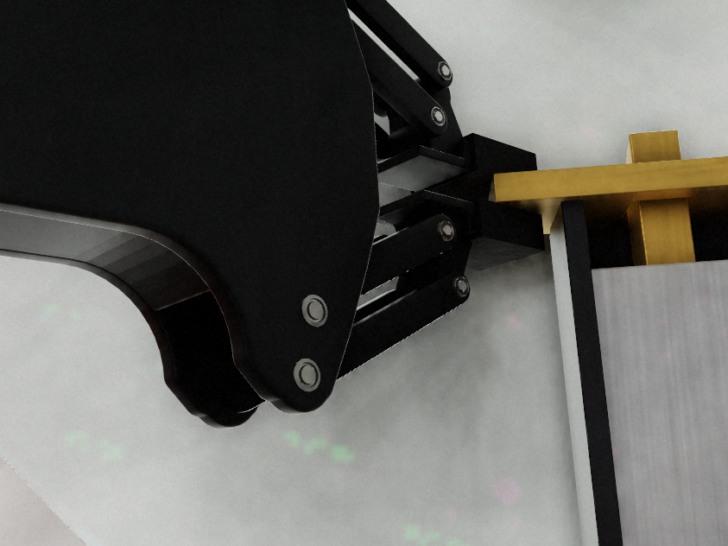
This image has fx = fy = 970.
Query: Which is at a greater distance from the camera, the surface at (365, 261) or the yellow-brown plate at (586, 204)?
Result: the yellow-brown plate at (586, 204)
Query: Need depth of the surface at (453, 439) from the camera.
Result: 0.202 m
Query: Give an estimate of the distance between the surface at (510, 118) and the yellow-brown plate at (586, 204).
Result: 0.037 m
Query: Is the surface at (509, 14) at less than 0.11 m from the camera?
Result: no
Query: please estimate depth for the surface at (517, 122)
Result: 0.221 m
Query: In this picture, how far from the camera is the surface at (128, 202)?
Result: 0.131 m
Query: the depth at the surface at (322, 314)?
Result: 0.149 m
